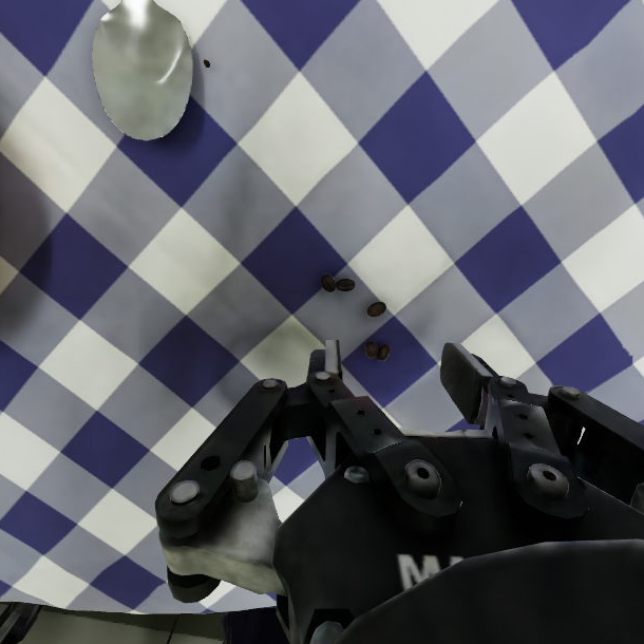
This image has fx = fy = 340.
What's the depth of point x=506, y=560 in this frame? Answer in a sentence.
The depth is 3.8 centimetres.

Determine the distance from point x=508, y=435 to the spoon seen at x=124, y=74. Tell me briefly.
Roughly 20.2 centimetres in a straight line.

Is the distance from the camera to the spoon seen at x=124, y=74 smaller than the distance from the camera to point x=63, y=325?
Yes.

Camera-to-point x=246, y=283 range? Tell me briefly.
Roughly 18.6 centimetres from the viewpoint.

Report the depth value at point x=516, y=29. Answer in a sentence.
It's roughly 14.8 centimetres from the lens.

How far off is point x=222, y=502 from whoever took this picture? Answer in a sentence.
It's roughly 7.8 centimetres from the lens.

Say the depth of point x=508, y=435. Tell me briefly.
Around 8.6 centimetres.

